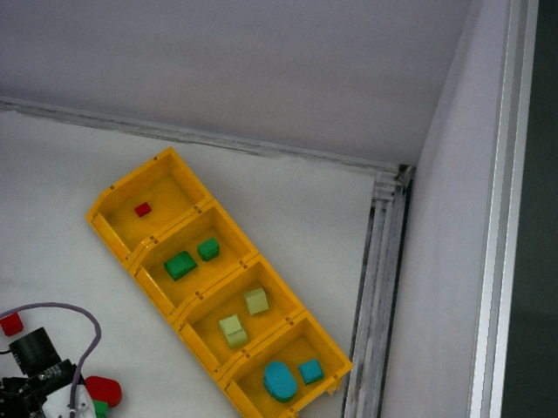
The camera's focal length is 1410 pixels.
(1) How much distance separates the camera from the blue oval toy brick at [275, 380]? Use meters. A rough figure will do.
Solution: About 2.3m
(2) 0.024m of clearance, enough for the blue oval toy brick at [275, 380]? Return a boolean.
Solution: False
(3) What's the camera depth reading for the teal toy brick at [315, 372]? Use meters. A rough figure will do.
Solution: About 2.3m
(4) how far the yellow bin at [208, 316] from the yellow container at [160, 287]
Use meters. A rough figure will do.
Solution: About 0.1m
